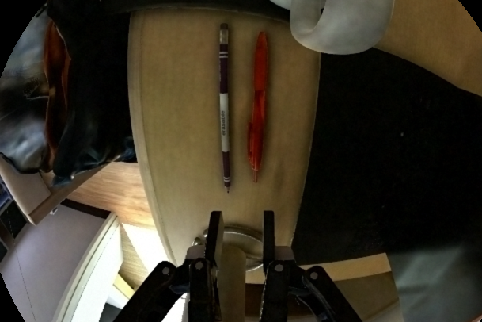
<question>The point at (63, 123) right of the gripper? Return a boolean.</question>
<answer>false</answer>
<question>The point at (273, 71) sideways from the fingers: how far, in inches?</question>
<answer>right by 1.1</answer>
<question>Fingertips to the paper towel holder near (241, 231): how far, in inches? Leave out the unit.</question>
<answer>5.4</answer>
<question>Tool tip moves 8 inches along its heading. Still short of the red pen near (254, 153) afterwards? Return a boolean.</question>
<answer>false</answer>
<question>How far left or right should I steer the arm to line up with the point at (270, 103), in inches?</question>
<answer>right by 1.0</answer>
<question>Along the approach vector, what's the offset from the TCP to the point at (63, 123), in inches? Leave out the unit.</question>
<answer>4.3</answer>
